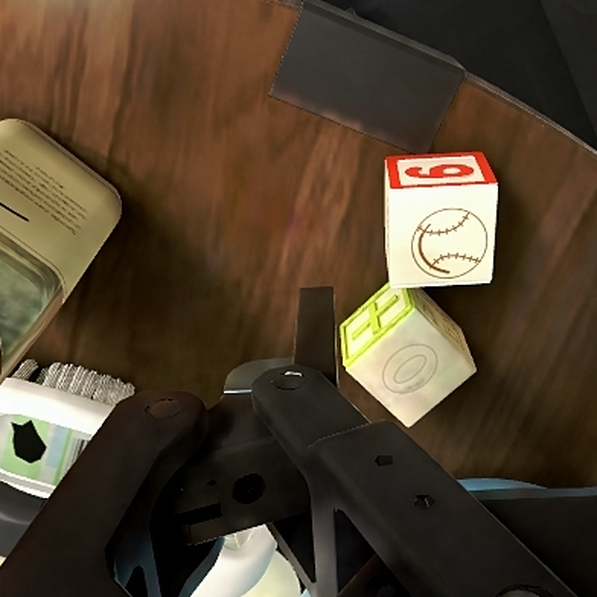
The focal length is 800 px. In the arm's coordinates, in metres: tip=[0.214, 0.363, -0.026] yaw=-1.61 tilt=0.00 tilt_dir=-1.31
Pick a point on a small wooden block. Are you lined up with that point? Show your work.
Small wooden block: pixel (433, 242)
Spot straight below the gripper: (439, 230)
Gap right in the picture: about -0.002 m
Gap up in the picture: about -0.003 m
Picture right, in the arm's axes = (cos(yaw), sin(yaw)) = (cos(-1.61), sin(-1.61)) = (-0.039, -0.999)
Picture up, in the arm's axes = (-sin(yaw), cos(yaw)) = (0.999, -0.039)
Move = gap right * picture right + gap up * picture up = -0.002 * (-0.039, -0.999) + (-0.003) * (0.999, -0.039) = (-0.003, 0.002) m
New position = tip + move = (0.214, 0.363) + (-0.003, 0.002) = (0.211, 0.365) m
Length of the move = sqrt((-0.003)^2 + 0.002^2) = 0.004 m
Lined up (within 0.02 m)? 0.004 < 0.02, so yes
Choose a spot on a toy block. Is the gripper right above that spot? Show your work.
Toy block: pixel (413, 372)
Spot straight below the gripper: (439, 230)
Gap right in the picture: about -0.006 m
Gap up in the picture: about -0.045 m
Picture right, in the arm's axes = (cos(yaw), sin(yaw)) = (cos(-1.61), sin(-1.61)) = (-0.039, -0.999)
Picture up, in the arm's axes = (-sin(yaw), cos(yaw)) = (0.999, -0.039)
Move = gap right * picture right + gap up * picture up = -0.006 * (-0.039, -0.999) + (-0.045) * (0.999, -0.039) = (-0.045, 0.008) m
New position = tip + move = (0.214, 0.363) + (-0.045, 0.008) = (0.169, 0.371) m
Length of the move = sqrt((-0.045)^2 + 0.008^2) = 0.046 m
Lined up (within 0.02 m)? 0.046 >= 0.02, so no
